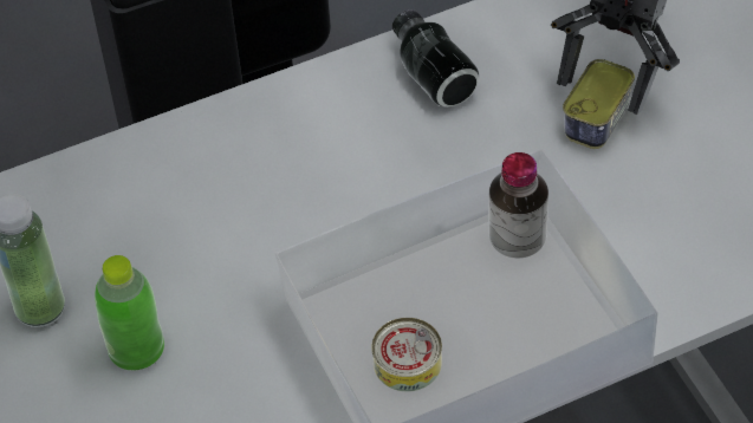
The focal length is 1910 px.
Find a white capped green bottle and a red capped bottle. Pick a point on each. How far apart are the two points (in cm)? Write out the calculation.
White capped green bottle: pixel (30, 240), depth ≈ 201.0 cm
Red capped bottle: pixel (525, 228), depth ≈ 210.8 cm
Offset across the image ≈ 52.7 cm
Depth offset = 210.8 − 201.0 = 9.8 cm
Total distance = √(offset across the image² + depth offset²) = √(52.7² + 9.8²) = 53.6 cm
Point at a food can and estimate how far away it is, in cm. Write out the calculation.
Pixel: (401, 365)
Edges: (406, 317), (406, 390)
Span in pixels = 390 − 317 = 73 px
Physical span ≈ 8.2 cm
Distance = focal length × physical span ÷ span in pixels = 1910 × 8.2 ÷ 73 = 214.5 cm
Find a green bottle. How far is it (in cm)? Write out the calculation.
Pixel: (134, 326)
Edges: (99, 327), (157, 313)
Span in pixels = √((157 − 99)² + (327 − 313)²) = 60 px
Physical span ≈ 6.2 cm
Distance = focal length × physical span ÷ span in pixels = 1910 × 6.2 ÷ 60 = 197.4 cm
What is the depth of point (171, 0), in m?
2.44
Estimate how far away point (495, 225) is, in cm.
212.2
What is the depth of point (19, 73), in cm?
345.1
